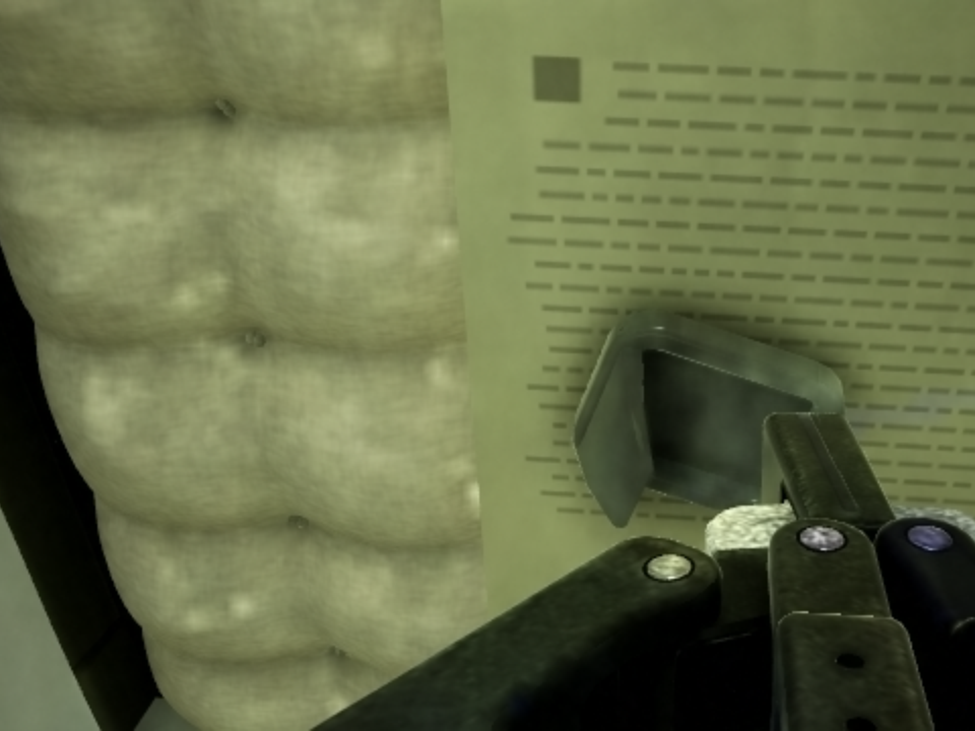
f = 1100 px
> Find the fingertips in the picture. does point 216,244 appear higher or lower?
Higher.
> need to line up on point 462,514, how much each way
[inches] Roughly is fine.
Left: 3 inches, down: 3 inches.
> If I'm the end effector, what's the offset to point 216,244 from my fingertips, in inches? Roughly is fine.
Left: 5 inches, up: 0 inches, forward: 5 inches.
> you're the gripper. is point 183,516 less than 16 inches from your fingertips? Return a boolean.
True
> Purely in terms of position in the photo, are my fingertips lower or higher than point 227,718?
Higher.
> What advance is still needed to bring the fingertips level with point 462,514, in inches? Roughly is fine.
5 inches.
